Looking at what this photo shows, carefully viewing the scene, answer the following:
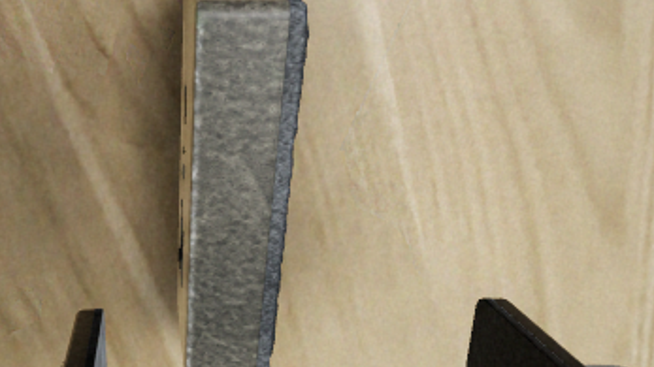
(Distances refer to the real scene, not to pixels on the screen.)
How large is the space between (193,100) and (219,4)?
26 millimetres

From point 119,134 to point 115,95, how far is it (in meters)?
0.014

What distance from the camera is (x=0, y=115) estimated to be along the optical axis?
0.725ft

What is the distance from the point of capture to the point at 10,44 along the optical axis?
21.3 cm

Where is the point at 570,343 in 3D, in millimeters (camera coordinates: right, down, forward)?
(103, 72, 325)

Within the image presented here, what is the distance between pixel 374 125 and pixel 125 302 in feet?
0.385

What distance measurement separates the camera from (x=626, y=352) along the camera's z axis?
1.097 ft

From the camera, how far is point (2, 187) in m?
0.231

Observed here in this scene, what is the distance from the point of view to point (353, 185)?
26.5cm

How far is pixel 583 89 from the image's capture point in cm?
27.1

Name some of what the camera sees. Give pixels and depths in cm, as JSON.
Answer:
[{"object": "grey block", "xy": [230, 76], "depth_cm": 18.4}]

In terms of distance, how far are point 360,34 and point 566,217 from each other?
0.115m

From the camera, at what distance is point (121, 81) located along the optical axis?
227mm

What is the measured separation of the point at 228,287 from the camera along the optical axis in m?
0.212

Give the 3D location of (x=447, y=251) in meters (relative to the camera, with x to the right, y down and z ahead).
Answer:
(0.046, 0.028, 0.288)
